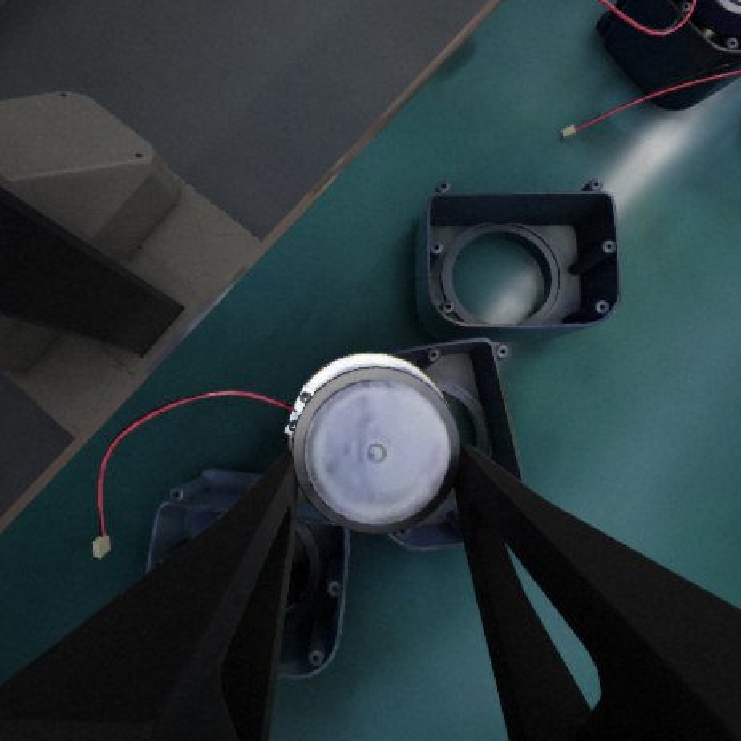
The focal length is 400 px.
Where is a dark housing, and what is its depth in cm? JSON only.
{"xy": [591, 283], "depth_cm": 18.0}
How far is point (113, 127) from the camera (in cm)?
66.9
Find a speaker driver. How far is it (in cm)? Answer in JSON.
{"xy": [366, 433], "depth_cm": 10.3}
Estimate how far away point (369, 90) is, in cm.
104.1
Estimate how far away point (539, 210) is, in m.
0.181
